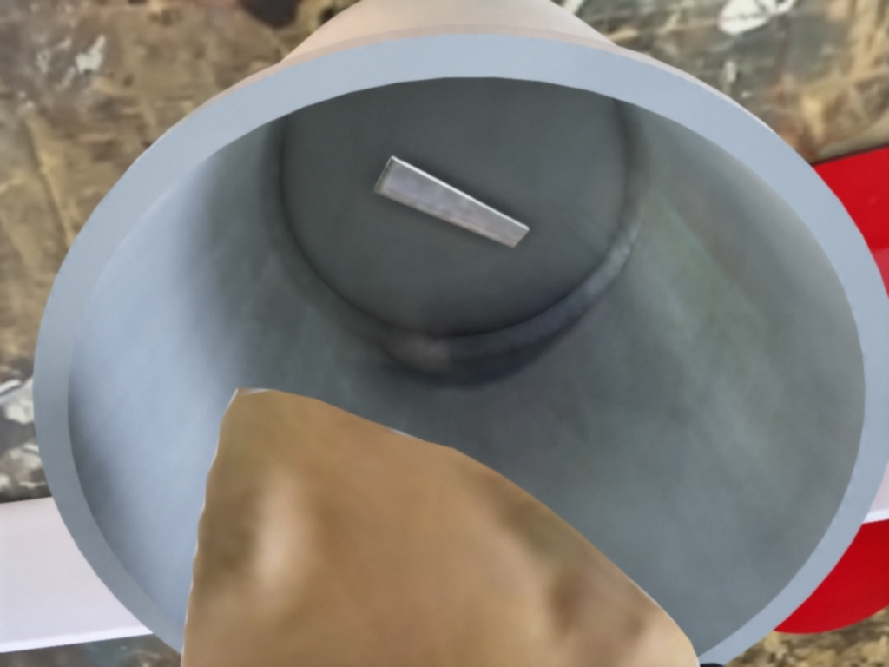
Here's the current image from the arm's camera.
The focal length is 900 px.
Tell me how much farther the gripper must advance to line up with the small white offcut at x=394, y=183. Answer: 13 cm
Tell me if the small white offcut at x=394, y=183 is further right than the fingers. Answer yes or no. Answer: no
